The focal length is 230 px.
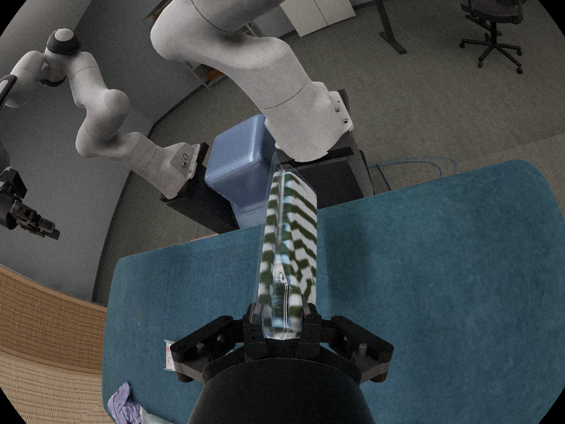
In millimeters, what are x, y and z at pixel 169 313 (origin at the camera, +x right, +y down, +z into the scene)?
(-290, 262, 500)

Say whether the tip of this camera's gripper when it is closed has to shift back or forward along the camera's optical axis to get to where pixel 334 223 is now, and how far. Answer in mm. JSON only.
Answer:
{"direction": "forward", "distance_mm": 190}

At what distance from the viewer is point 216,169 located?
60.6 cm

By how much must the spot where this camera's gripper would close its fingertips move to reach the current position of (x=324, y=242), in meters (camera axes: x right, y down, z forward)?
(0.072, -0.038, 0.184)

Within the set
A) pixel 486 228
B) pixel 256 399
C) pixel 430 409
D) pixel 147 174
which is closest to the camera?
pixel 256 399

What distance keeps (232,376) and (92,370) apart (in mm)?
1607

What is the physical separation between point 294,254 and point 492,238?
0.296 meters

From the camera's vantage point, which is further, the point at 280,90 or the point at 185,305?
the point at 185,305

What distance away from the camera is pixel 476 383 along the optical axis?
16.0 cm

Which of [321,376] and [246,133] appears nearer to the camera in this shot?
[321,376]

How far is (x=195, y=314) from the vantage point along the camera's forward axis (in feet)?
1.492

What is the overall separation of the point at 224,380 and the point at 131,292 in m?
0.806

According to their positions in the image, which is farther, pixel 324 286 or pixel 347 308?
pixel 324 286

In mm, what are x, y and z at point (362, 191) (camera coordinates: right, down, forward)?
(196, -50, 539)

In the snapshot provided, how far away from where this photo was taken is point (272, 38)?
294 mm

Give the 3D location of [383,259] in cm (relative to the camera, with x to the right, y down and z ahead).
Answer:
(15.1, 7.2, 31.7)

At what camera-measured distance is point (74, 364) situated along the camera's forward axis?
2.341ft

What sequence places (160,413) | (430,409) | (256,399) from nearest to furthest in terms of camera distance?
(256,399)
(430,409)
(160,413)

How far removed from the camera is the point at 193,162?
71.1 cm

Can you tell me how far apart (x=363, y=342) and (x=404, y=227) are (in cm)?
25.1

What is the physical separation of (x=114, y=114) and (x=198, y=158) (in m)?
0.329

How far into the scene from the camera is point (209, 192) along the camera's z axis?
771 millimetres

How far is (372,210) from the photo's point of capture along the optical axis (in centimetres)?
36.0

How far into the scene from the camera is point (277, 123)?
0.398 m

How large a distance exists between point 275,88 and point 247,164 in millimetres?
261

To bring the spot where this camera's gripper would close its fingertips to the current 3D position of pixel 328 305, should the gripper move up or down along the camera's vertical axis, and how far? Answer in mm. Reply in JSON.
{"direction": "down", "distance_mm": 54}

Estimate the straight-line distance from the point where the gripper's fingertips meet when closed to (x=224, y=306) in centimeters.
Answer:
27.7
